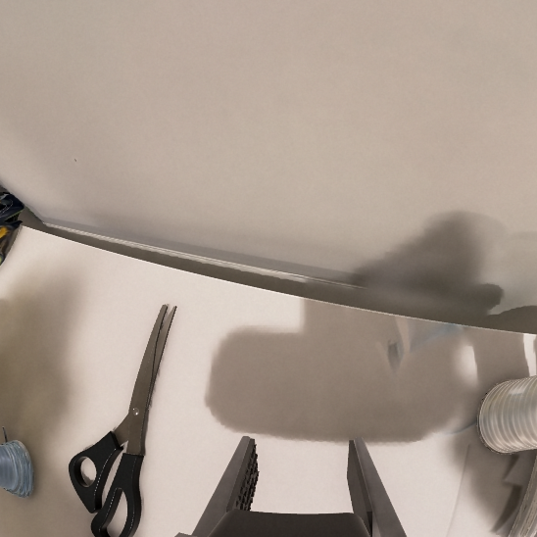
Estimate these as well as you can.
[request] The spot at 143,306 closer than 0.1 m to the fingertips?
[reply] no
[request] In the direction the gripper is pointing, how far off is the black handled scissors at pixel 131,463 in m?
[reply] 0.029
[request] Is the spot at 422,349 within a radius of 0.15 m around the gripper fingertips?
[reply] yes
[request] To get the tool pointing straight at the black handled scissors at pixel 131,463, which way do I go and by how much in m? Count left and down as positive.
[reply] 0.122, 0.049
